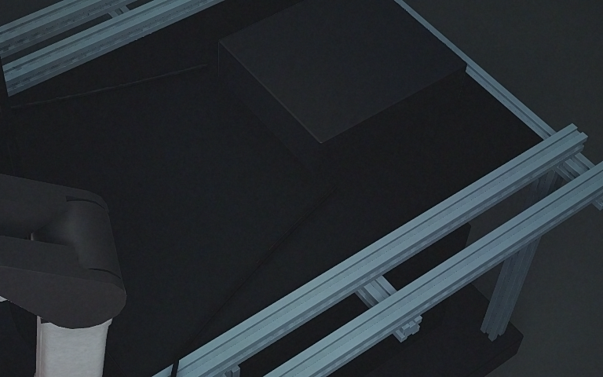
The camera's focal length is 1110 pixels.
Need depth of the spot at x=49, y=47 from the camera. Answer in a sentence. -> The distance from the camera to the spot at x=49, y=47 is 1.56 metres.
closer to camera: the spot at x=467, y=318 or the spot at x=203, y=276? Answer in a sentence. -> Checking the spot at x=467, y=318 against the spot at x=203, y=276, the one with less depth is the spot at x=203, y=276.
The spot at x=118, y=98 is how far from the spot at x=49, y=47? Answer in a sentence. -> The vector from the spot at x=49, y=47 to the spot at x=118, y=98 has a length of 0.13 metres.
From this vantage point, how far off is the spot at x=83, y=173? Answer in a sentence. -> The spot at x=83, y=173 has a depth from the camera of 1.45 metres.
